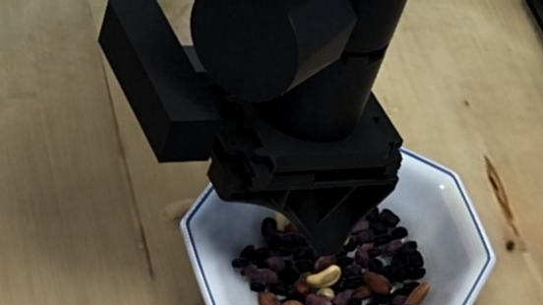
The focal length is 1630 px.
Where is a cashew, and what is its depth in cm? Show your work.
Position in the image: (331, 274)
Opposite edges: (309, 285), (340, 271)
Apparent span = √((340 − 309)² + (285 − 271)²) = 34 px
Physical span ≈ 1.9 cm
Depth = focal length × physical span / apparent span = 1630 × 1.9 / 34 = 91.1 cm
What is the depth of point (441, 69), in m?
1.081
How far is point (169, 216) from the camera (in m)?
0.977
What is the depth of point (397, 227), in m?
0.962
